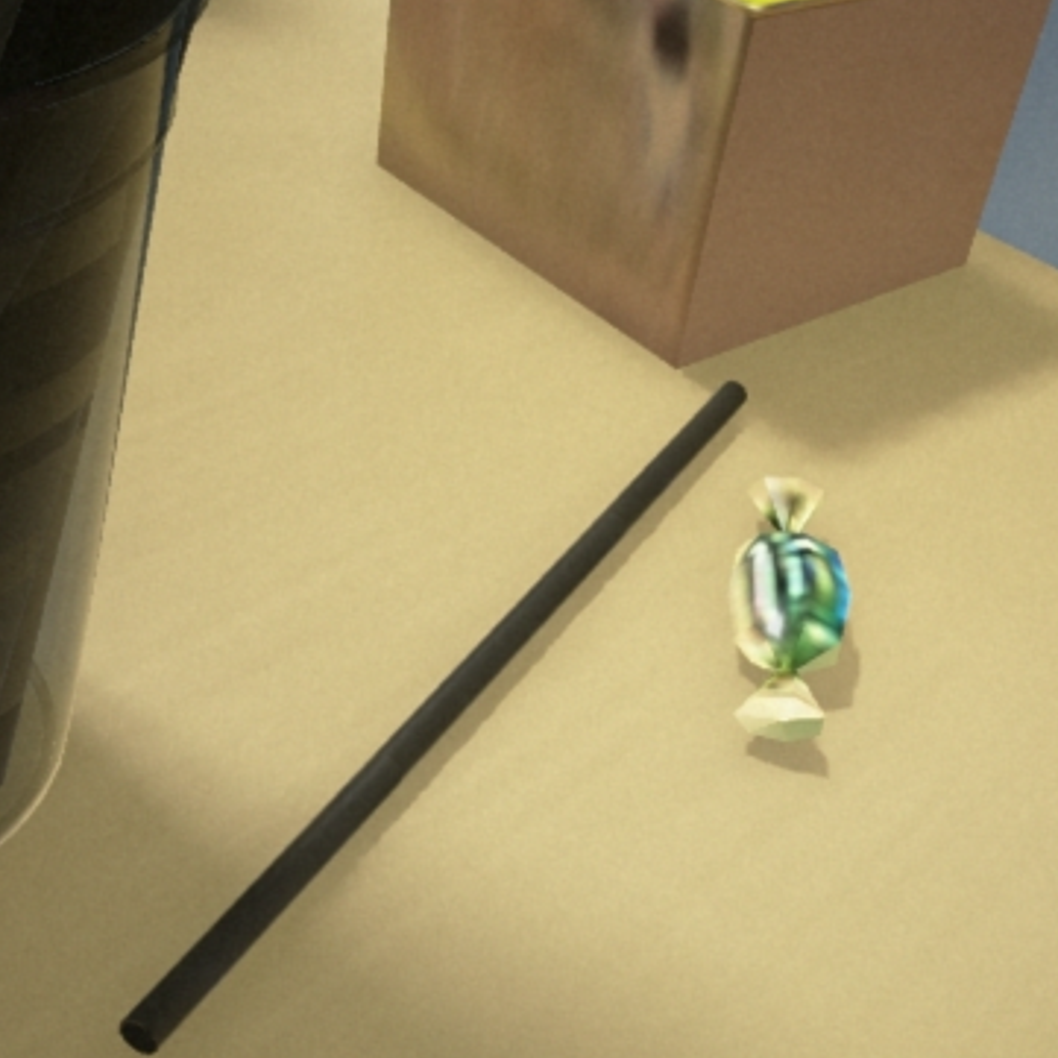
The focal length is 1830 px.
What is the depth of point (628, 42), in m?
0.36
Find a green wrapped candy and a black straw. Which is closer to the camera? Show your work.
Green wrapped candy: at (786, 634), depth ~ 31.1 cm
Black straw: at (320, 842), depth ~ 25.8 cm
Depths: 25.8 < 31.1
Closer: black straw
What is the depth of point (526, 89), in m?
0.39
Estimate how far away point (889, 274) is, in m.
0.43
